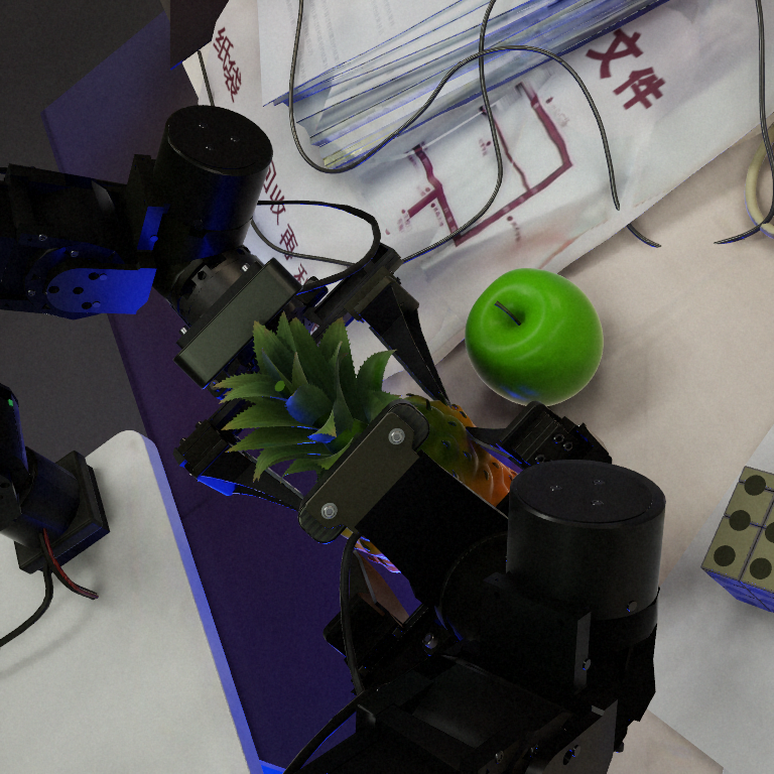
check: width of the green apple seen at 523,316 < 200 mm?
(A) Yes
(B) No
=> A
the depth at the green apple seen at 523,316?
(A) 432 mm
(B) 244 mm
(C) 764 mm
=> C
